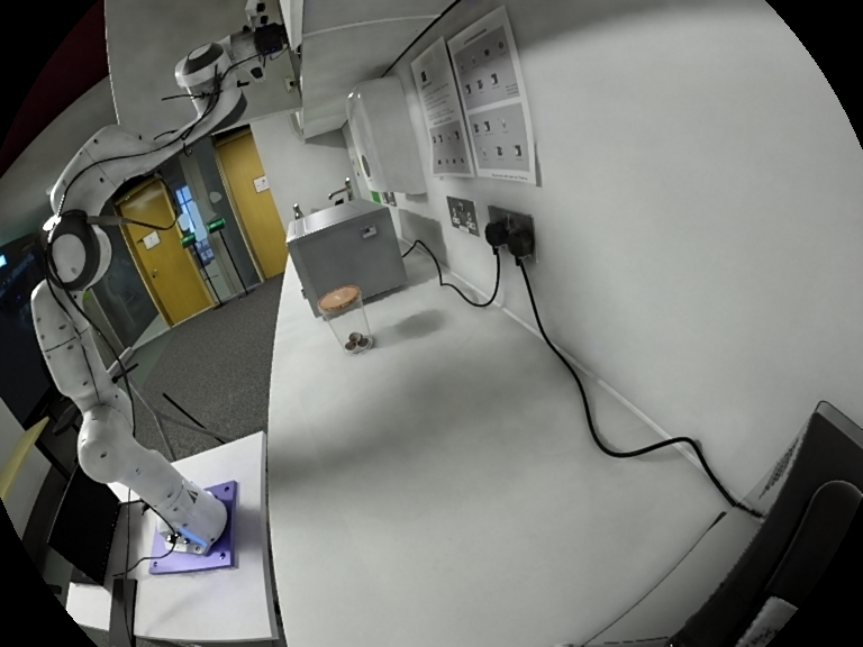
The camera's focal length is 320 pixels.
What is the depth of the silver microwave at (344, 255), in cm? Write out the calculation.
True size: about 29.3 cm
Edge pixels: (296, 271), (397, 238)
Size in pixels = sqrt((397 - 296)^2 + (271 - 238)^2) = 106 px
Depth = focal length * true size / size in pixels = 320 * 29.3 / 106 = 88.5 cm
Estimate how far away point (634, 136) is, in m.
0.251
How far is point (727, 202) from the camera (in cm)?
18.6
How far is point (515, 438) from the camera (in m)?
0.437
